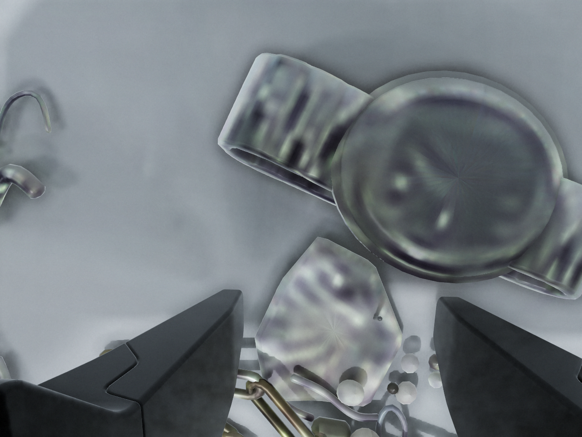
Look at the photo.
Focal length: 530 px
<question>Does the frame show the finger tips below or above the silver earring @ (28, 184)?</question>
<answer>Below</answer>
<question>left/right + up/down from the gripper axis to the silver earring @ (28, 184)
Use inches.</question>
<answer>Left by 2.6 in, up by 1.0 in</answer>
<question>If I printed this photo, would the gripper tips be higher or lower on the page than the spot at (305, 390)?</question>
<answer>Higher</answer>
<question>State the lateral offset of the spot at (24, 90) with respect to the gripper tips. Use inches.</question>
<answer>Left by 2.7 in</answer>
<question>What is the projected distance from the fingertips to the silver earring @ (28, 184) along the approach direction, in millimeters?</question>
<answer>8 mm</answer>
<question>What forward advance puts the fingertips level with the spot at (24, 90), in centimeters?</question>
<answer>1.5 cm</answer>
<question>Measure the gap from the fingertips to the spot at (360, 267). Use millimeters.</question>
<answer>12 mm</answer>
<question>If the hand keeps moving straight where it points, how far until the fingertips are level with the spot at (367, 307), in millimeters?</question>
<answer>6 mm</answer>
